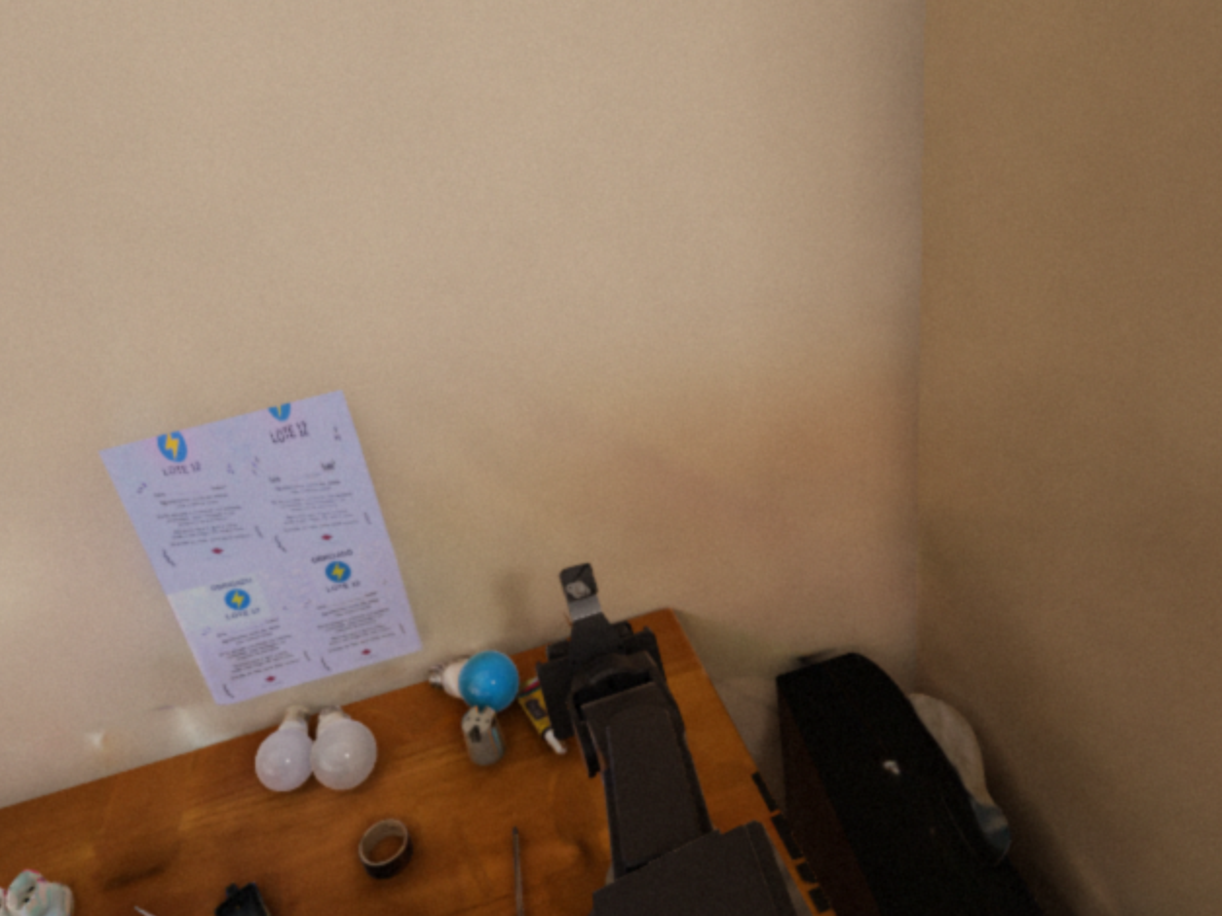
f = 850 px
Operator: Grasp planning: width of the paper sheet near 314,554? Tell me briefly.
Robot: Maybe 207 millimetres.
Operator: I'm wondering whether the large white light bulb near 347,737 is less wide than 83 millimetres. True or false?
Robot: True.
